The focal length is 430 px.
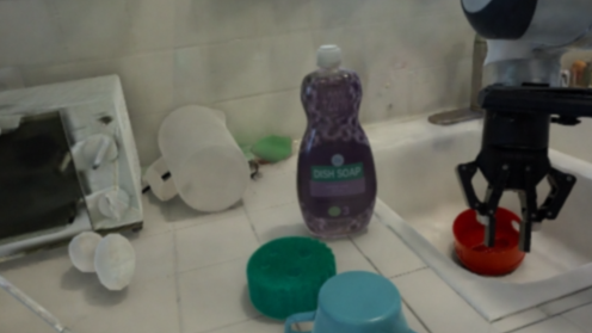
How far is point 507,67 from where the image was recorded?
20.52 inches

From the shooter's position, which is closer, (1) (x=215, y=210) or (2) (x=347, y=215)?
(2) (x=347, y=215)

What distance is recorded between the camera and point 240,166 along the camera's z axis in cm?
65.2

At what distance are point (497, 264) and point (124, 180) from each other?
2.086 ft

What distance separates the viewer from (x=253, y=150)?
79.5 cm

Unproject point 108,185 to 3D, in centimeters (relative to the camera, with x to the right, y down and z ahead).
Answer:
(-25.0, 2.5, 57.4)

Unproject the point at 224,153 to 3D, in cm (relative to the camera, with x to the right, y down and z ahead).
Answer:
(-10.5, -2.0, 63.5)

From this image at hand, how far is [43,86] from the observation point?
2.249 ft

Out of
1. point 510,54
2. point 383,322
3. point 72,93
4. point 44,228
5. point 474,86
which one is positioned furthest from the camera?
point 474,86

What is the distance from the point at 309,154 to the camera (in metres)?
0.528

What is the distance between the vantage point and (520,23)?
426mm

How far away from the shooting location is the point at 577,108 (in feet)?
1.476

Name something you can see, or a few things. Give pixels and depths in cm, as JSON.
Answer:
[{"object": "green curved sheet", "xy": [278, 145], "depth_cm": 84.2}, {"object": "white container", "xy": [195, 140], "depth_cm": 64.2}, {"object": "purple dish soap bottle", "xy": [327, 90], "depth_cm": 49.1}, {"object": "white ovoid", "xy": [112, 252], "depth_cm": 47.3}]

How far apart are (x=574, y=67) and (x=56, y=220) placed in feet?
3.778

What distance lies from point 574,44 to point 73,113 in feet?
1.899

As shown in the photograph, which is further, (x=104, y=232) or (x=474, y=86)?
(x=474, y=86)

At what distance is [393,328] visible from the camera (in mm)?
350

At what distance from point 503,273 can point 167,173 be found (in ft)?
2.085
